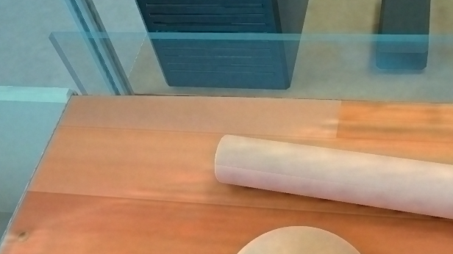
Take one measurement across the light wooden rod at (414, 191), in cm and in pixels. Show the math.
Actual size ~ 1.6 cm
Edge pixels: (412, 212), (419, 160)
Size in pixels = sqrt((419 - 412)**2 + (212 - 160)**2) = 52 px
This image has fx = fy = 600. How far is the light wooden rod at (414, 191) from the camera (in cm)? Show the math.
Depth = focal length * actual size / size in pixels = 600 * 1.6 / 52 = 18.5 cm
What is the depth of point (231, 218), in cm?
19.4
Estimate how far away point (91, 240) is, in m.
0.196
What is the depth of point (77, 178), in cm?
21.2
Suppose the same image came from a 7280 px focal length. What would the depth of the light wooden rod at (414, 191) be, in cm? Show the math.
Depth = focal length * actual size / size in pixels = 7280 * 1.6 / 52 = 224.0 cm
